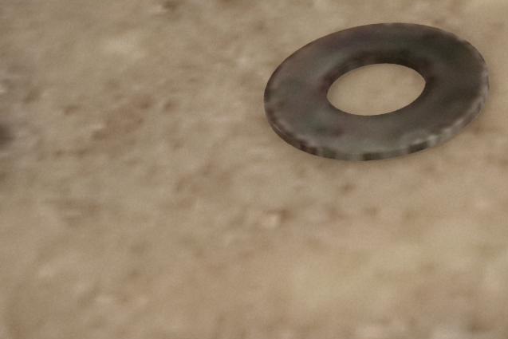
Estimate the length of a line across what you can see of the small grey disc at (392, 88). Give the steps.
Physical size: about 5.6 cm
Edge pixels: (264, 109), (488, 74)
Apparent size = sqrt((488 - 264)^2 + (109 - 74)^2) = 227 px
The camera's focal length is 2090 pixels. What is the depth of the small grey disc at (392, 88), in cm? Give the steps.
Distance = focal length * physical size / apparent size = 2090 * 5.6 / 227 = 51.6 cm
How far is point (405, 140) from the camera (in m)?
0.498
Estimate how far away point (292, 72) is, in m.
0.529
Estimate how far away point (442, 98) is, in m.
0.510
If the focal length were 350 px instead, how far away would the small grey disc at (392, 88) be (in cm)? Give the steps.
Distance = focal length * physical size / apparent size = 350 * 5.6 / 227 = 8.6 cm
